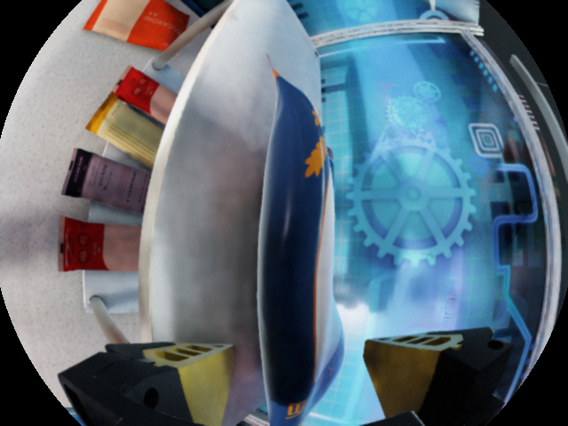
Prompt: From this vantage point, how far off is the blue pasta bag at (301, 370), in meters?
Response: about 0.071 meters

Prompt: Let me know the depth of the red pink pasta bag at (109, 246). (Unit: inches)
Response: about 8.7 inches

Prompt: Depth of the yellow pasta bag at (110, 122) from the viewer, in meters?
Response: about 0.215 meters

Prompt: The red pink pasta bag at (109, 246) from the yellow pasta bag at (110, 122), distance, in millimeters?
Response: about 195 millimeters

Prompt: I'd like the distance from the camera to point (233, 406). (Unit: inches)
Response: about 3.6 inches

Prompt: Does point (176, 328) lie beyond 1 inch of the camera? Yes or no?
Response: yes

